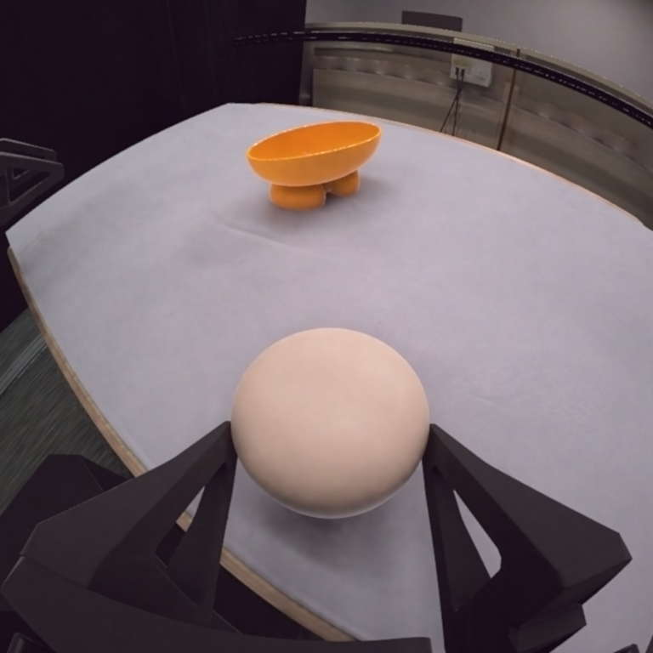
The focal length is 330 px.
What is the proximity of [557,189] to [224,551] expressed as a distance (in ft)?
1.572

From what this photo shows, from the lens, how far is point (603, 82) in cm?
65.5

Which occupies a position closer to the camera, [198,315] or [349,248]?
[198,315]

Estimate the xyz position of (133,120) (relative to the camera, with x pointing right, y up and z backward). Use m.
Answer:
(-0.828, 0.887, -1.064)

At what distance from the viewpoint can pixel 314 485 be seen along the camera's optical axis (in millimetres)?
85

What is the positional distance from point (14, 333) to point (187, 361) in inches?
57.03

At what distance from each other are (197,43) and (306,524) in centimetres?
184.9

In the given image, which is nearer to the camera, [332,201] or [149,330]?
[149,330]

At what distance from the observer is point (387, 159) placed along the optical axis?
0.342 m

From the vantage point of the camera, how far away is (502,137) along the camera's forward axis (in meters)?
1.076

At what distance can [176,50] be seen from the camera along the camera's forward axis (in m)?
1.055

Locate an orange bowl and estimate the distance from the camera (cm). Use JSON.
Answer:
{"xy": [337, 157], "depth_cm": 23.4}

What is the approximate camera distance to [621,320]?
19.0 cm

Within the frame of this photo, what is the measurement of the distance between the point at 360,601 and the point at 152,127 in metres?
1.662

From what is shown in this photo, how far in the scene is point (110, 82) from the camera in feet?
2.858

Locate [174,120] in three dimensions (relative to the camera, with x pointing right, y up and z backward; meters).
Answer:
(-0.726, 0.986, -1.258)

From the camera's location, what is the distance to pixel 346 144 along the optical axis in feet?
0.962

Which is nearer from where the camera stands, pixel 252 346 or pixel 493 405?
pixel 493 405
